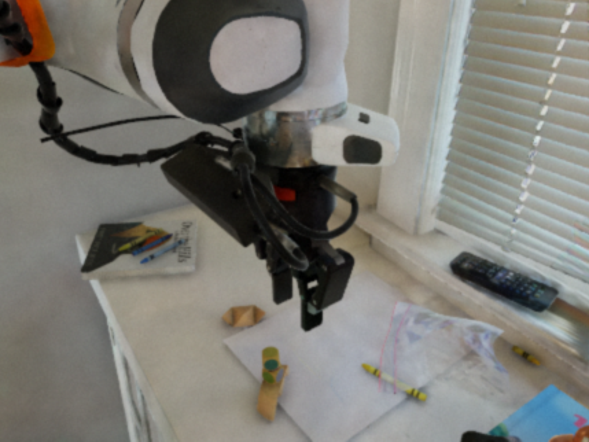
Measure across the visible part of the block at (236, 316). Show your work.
Real size: about 6.2 cm
Edge pixels: (221, 318), (264, 314)
Apparent size = sqrt((264 - 221)^2 + (318 - 314)^2) = 43 px
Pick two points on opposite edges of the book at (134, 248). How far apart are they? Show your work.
Real size: about 18.3 cm
Edge pixels: (88, 252), (196, 245)
Apparent size = sqrt((196 - 88)^2 + (252 - 245)^2) = 108 px
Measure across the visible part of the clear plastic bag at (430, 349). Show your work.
Real size: about 13.6 cm
Edge pixels: (383, 346), (494, 354)
Apparent size = sqrt((494 - 383)^2 + (354 - 346)^2) = 111 px
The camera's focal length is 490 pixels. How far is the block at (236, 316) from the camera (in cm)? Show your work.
Depth = focal length * real size / apparent size = 490 * 6.2 / 43 = 70.7 cm
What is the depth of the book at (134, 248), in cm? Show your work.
Depth = focal length * real size / apparent size = 490 * 18.3 / 108 = 83.0 cm
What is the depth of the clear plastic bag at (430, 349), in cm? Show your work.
Depth = focal length * real size / apparent size = 490 * 13.6 / 111 = 60.0 cm
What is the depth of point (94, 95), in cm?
85.8
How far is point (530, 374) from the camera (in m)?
0.64
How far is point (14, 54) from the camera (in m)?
0.32
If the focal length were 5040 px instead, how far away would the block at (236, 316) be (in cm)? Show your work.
Depth = focal length * real size / apparent size = 5040 * 6.2 / 43 = 726.7 cm
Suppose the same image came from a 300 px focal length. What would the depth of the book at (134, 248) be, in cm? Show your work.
Depth = focal length * real size / apparent size = 300 * 18.3 / 108 = 50.8 cm
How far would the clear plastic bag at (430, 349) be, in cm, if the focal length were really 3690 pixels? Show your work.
Depth = focal length * real size / apparent size = 3690 * 13.6 / 111 = 452.1 cm
